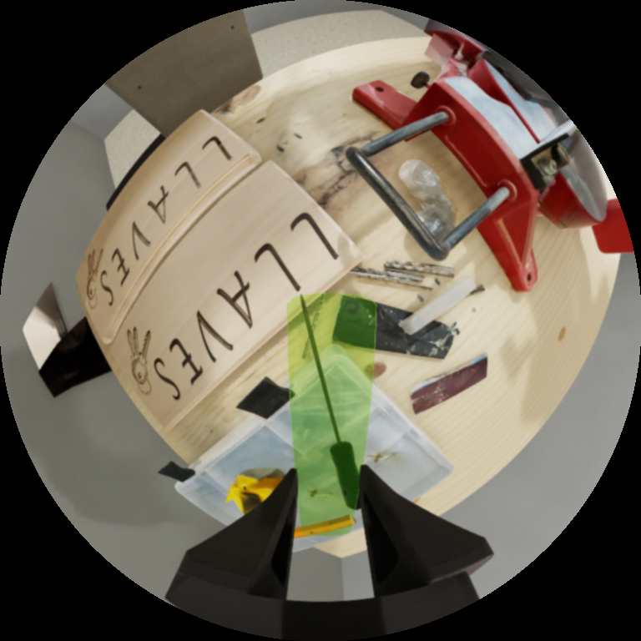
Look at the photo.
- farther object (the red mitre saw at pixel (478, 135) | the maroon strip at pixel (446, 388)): The maroon strip
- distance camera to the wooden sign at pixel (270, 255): 17.1 cm
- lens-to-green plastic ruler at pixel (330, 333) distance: 8.3 cm
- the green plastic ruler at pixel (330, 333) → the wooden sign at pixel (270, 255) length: 11.4 cm
